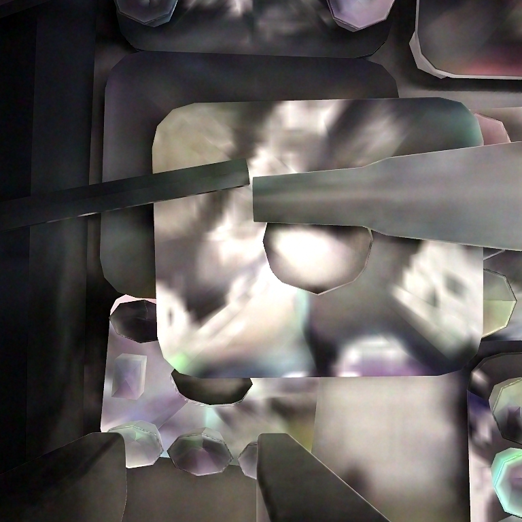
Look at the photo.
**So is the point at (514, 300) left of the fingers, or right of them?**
It's right for the point at (514, 300).

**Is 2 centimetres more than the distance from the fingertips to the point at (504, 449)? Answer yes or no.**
no

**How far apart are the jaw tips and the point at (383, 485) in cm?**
3.7 centimetres, roughly.

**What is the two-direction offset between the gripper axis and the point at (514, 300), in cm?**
Move the gripper 4.8 centimetres right and 2.2 centimetres up.

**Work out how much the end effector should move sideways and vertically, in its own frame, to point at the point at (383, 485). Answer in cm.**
The in-plane displacement from the gripper axis to the point at (383, 485) amounts to 3.1 centimetres right and 1.2 centimetres down.

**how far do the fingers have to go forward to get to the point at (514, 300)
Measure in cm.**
Around 1.0 centimetres forward.

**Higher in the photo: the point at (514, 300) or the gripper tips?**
In the photo, the point at (514, 300) appears higher than the gripper tips.

